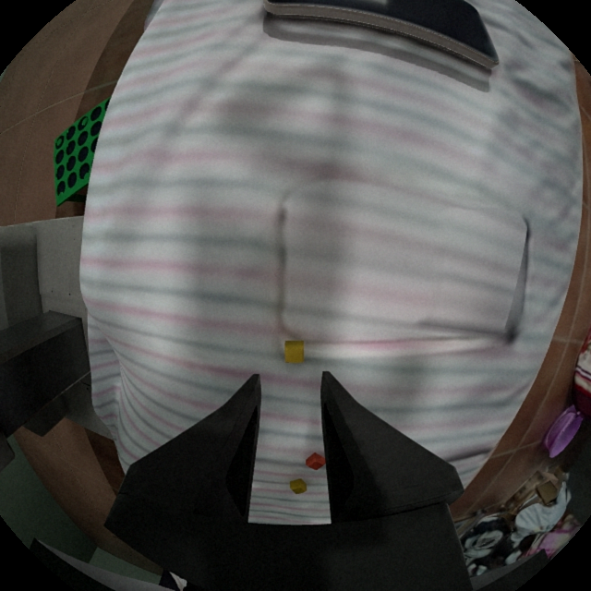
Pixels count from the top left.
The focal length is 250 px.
State whether the surface at <319, 8> appears left or right of the gripper. Tell me briefly. Answer: Right, that's it.
Across and up/down, how far is the surface at <289, 12> from where the TCP is pointing? Tell me briefly. Answer: About 0.1 cm left and 19.9 cm up.
Give the straight-line distance between the surface at <41, 379> and the tool tip. Tell me briefly. Answer: I'd put it at 44.1 cm.
if the hand moves 11 cm straight ahead, does it still fall short of the surface at <289, 12> Answer: No.
How far should the end effector advance along its axis to be level with the surface at <319, 8>? Tell me briefly. Answer: Still 4.8 cm.
